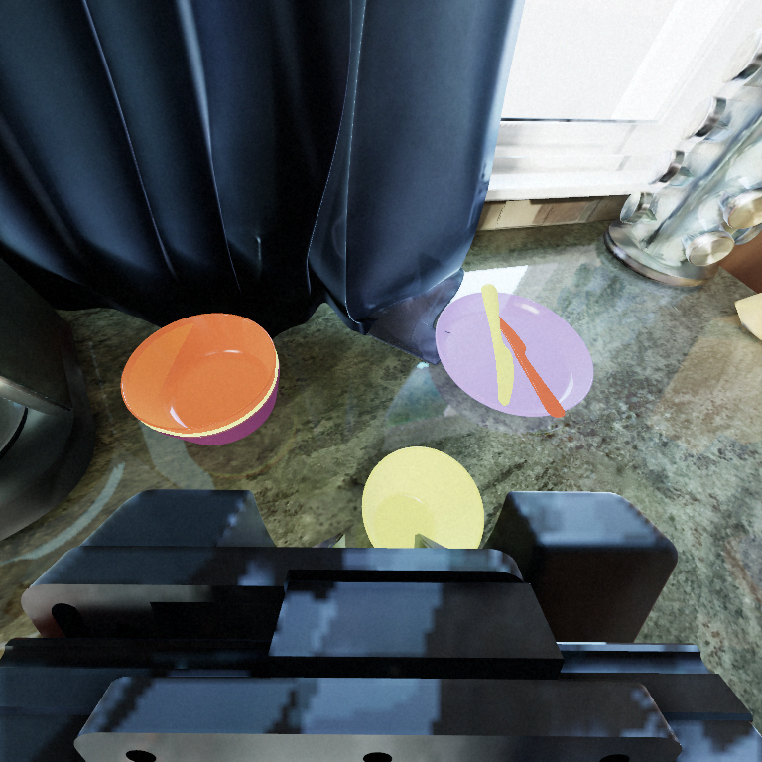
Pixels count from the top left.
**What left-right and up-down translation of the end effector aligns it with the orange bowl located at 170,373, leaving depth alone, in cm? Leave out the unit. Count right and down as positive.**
[-20.0, -2.5]

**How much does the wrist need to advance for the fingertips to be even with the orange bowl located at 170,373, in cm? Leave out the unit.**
16.2

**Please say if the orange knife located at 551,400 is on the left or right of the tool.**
right

